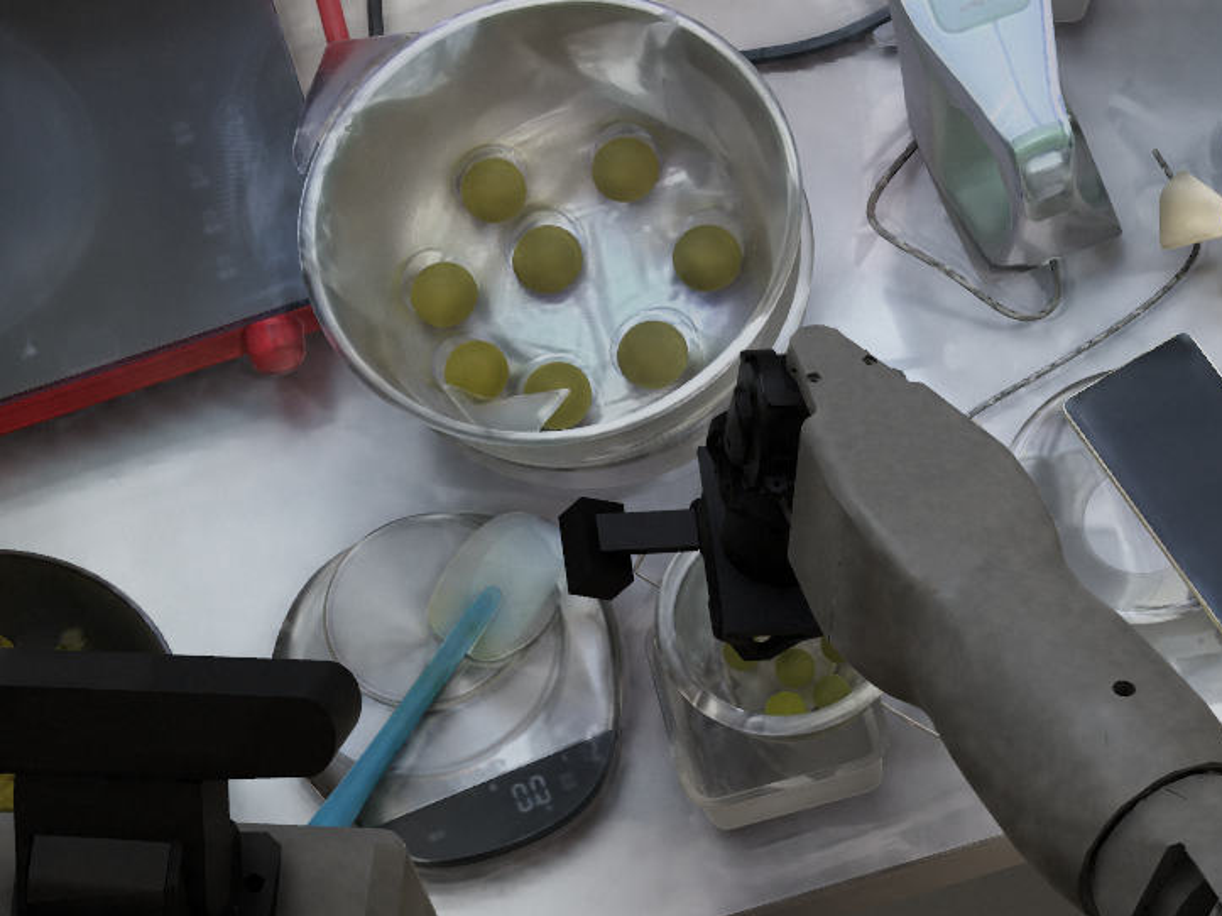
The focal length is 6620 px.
Do you know how wide the olive-green ball at 551,252 is, in m?
Answer:
My estimate is 0.03 m.
